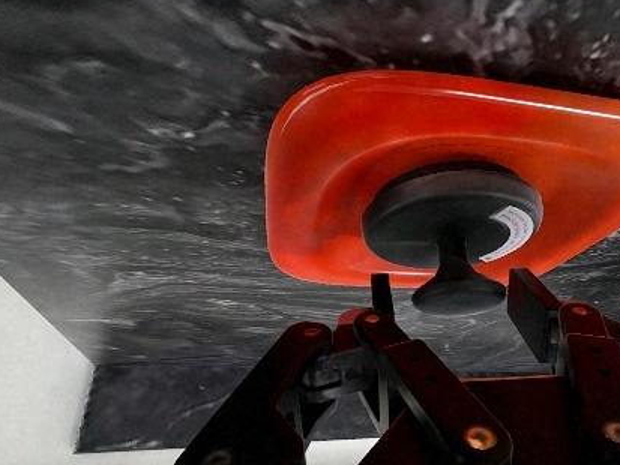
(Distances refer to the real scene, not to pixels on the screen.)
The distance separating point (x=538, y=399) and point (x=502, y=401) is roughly 0.8 centimeters.
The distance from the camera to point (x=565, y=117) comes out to 10.2 centimeters.
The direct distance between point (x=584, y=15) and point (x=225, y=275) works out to 22.0 centimeters.
